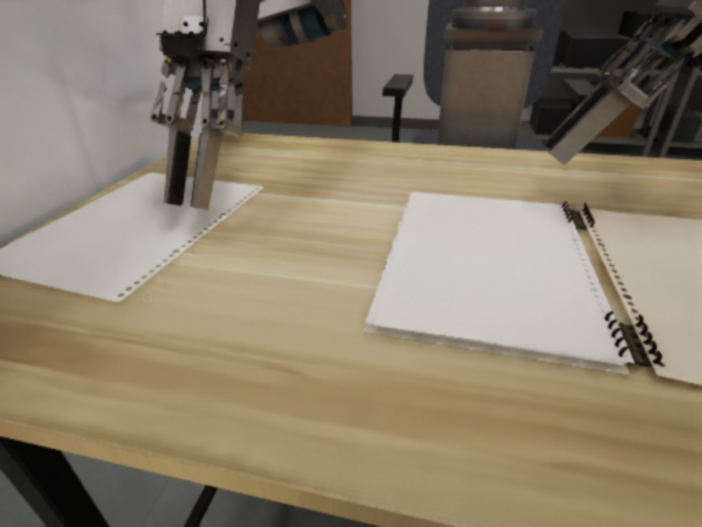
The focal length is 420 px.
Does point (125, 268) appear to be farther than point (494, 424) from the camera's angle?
Yes

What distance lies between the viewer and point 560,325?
31.4 centimetres

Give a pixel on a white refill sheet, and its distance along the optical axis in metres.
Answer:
[117,243], 0.436 metres

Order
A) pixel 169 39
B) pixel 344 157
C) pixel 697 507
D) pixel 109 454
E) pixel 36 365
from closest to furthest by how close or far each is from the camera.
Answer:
pixel 697 507 → pixel 109 454 → pixel 36 365 → pixel 169 39 → pixel 344 157

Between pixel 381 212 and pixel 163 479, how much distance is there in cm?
89.6

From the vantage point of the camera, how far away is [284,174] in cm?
59.7

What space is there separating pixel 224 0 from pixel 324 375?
1.158 ft

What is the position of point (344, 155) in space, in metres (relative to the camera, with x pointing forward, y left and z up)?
(0.663, 0.010, 0.168)

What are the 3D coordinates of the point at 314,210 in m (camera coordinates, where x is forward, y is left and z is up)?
(0.501, 0.043, 0.062)

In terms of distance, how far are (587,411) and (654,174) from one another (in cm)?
47.0

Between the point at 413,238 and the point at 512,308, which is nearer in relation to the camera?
the point at 512,308

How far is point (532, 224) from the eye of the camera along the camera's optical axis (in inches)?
17.60

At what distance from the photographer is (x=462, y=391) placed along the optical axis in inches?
10.82

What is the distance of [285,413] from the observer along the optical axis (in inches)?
10.32

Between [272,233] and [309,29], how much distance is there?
438mm

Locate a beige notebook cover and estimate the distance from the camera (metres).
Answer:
(643,250), 0.414 metres

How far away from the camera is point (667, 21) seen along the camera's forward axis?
14.38 inches

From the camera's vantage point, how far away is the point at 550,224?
44.7 centimetres

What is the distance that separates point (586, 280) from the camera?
0.361 meters
